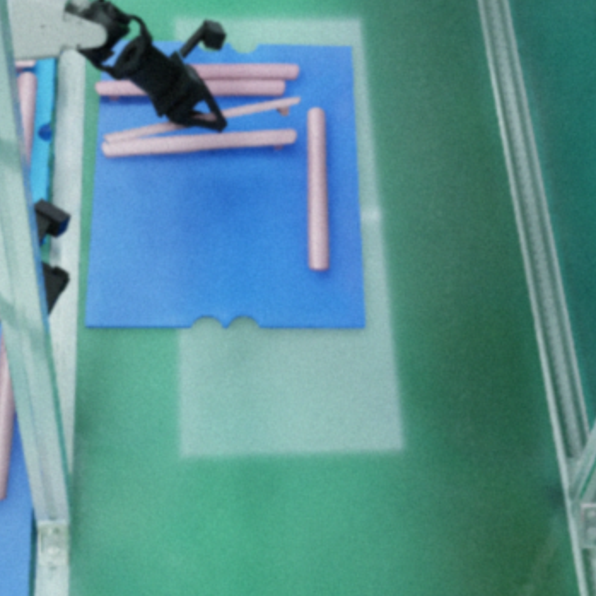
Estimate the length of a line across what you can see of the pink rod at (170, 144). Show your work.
Actual size ≈ 26.9 cm
Opposite edges: (102, 148), (295, 138)
Apparent size = sqrt((295 - 102)^2 + (148 - 138)^2) = 193 px
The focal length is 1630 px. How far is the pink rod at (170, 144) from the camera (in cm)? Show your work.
Distance from the camera = focal length * actual size / apparent size = 1630 * 26.9 / 193 = 227.2 cm
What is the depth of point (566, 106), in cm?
244.2
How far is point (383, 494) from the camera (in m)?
2.027
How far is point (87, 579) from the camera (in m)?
1.921
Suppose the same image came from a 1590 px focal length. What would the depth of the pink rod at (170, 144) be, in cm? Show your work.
Distance from the camera = focal length * actual size / apparent size = 1590 * 26.9 / 193 = 221.6 cm
